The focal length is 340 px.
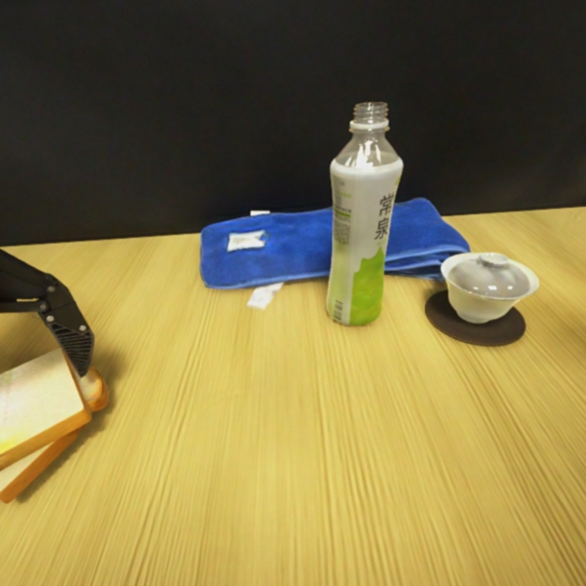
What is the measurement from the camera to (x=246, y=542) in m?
0.216

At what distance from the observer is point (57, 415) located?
248mm

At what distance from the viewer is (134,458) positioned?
26.5 centimetres

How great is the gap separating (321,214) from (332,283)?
0.202m

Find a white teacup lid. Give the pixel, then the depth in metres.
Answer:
(492, 271), 0.342 metres

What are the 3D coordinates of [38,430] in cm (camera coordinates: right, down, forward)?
(-19.1, 10.3, 23.8)

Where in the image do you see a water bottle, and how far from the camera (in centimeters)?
(358, 276), 34.8 centimeters

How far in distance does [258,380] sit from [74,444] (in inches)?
6.67

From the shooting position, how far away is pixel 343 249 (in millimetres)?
338

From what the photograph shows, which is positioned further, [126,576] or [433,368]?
[433,368]

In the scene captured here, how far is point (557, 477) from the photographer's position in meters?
0.247

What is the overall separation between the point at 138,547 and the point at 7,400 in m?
0.162

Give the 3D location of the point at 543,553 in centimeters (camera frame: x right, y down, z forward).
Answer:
(15.3, 16.1, 21.0)

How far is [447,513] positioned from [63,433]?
0.287 metres

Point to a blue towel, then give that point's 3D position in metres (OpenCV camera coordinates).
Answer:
(246, 241), at (-0.069, -0.073, 0.488)

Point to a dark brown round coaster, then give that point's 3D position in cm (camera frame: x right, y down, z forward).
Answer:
(502,335), at (21.6, 4.5, 36.2)

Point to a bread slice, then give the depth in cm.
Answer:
(10,480), 22.2 cm

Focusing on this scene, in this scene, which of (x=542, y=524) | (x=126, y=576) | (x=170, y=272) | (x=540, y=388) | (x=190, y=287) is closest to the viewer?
(x=126, y=576)

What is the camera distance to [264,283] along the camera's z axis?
45.4 cm

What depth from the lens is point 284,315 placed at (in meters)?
0.408

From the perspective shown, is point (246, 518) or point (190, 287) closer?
point (246, 518)

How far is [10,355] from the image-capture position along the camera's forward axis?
0.369 m
